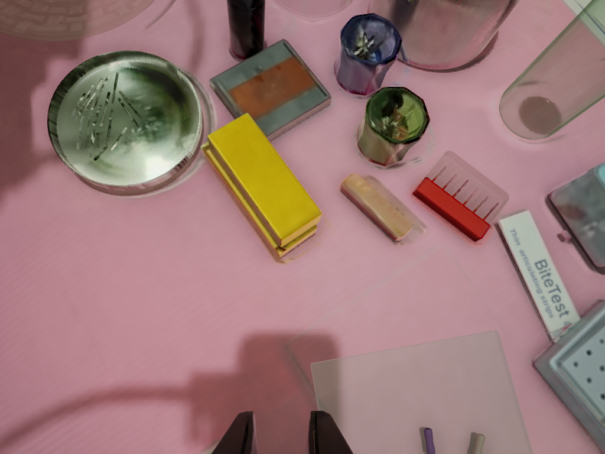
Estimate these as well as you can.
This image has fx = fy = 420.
the red bur stand located at 461,203 offset from gripper (L/R) (mm; use signs: + is right): 89
the white articulating paper booklet located at 544,282 left-right relation to gripper: right
offset from gripper axis to the round metal dish located at 158,104 (mm; use signs: + is right and up): [-65, 59]
closer_to_gripper pixel 519,213 or the yellow box located at 280,194: yellow box located at 280,194
horizontal and vertical TCP correction for pixel 243,201 (mm; positive means right and up): [-19, 17]
required vertical gripper shift to the red bur stand located at 461,203, wrist frame (mm; positive means up): 13
